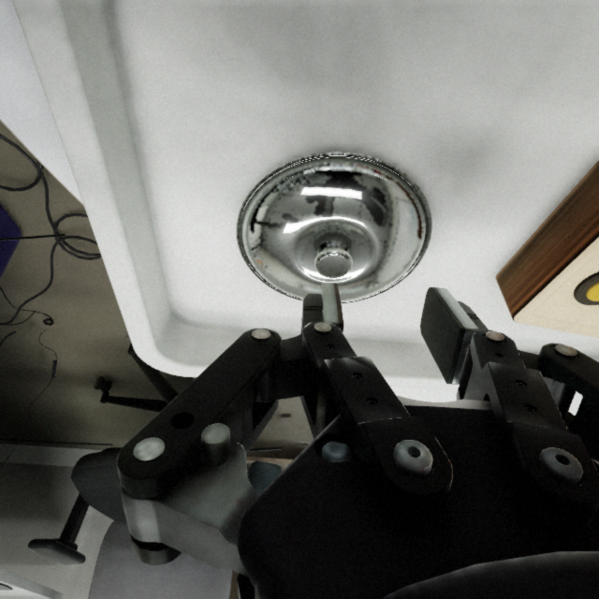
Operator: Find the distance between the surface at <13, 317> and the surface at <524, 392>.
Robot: about 67.3 inches
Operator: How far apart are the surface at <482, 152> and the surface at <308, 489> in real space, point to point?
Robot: about 5.9 inches
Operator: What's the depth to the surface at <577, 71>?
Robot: about 5.6 inches
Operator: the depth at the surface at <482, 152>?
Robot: about 6.6 inches
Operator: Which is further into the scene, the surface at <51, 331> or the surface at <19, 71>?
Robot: the surface at <51, 331>
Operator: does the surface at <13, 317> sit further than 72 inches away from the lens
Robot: no
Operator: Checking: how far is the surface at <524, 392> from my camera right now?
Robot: about 3.6 inches
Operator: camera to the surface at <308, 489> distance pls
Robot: about 2.9 inches
